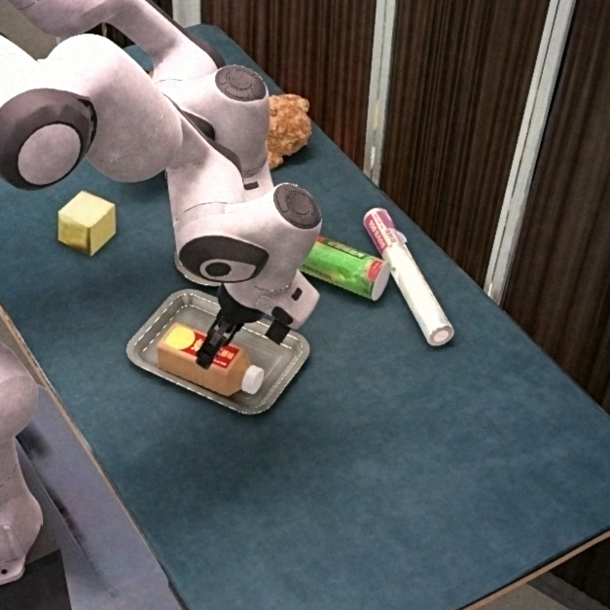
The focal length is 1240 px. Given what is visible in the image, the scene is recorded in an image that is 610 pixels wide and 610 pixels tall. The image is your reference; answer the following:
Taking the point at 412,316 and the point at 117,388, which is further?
the point at 412,316

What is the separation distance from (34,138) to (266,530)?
71.8 centimetres

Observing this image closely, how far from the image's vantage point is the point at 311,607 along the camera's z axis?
1597 mm

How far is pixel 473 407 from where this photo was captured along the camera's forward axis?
184.1 centimetres

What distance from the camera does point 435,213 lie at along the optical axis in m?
2.22

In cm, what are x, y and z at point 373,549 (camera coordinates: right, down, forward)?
(9.1, 32.6, 166.2)

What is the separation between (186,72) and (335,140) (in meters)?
0.81

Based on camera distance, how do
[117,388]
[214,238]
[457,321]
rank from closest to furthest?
1. [214,238]
2. [117,388]
3. [457,321]

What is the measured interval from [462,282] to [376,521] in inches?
19.46

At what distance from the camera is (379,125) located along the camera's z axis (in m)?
2.36

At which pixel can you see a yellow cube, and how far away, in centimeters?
[85, 231], 200.5 centimeters

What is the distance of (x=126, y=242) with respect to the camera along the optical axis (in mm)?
2061

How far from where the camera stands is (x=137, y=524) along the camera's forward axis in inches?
65.96

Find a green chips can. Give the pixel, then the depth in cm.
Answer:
(344, 262), 195.9 cm

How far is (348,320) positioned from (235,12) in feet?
2.71

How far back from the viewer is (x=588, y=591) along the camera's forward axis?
235.9 centimetres

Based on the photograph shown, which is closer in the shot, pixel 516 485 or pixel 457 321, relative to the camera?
pixel 516 485

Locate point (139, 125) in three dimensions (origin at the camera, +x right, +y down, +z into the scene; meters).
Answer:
(-0.174, -0.188, 1.306)

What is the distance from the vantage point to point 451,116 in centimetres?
206.6
